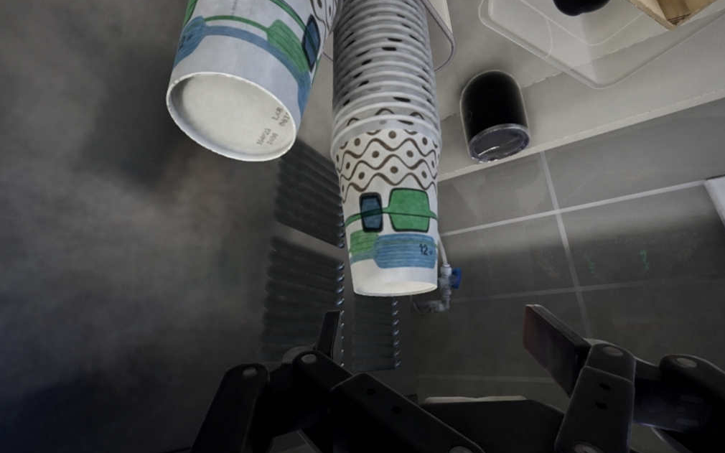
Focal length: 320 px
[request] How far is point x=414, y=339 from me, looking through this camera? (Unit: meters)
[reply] about 0.489 meters
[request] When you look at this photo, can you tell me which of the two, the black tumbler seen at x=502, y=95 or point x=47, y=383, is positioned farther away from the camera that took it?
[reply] the black tumbler seen at x=502, y=95
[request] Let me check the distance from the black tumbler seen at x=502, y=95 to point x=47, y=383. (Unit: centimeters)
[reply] about 50.0 centimeters
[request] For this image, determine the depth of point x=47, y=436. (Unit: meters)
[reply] about 0.126 meters
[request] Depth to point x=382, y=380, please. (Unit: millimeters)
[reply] about 333 millimeters
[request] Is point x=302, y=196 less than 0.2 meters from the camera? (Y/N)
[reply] N
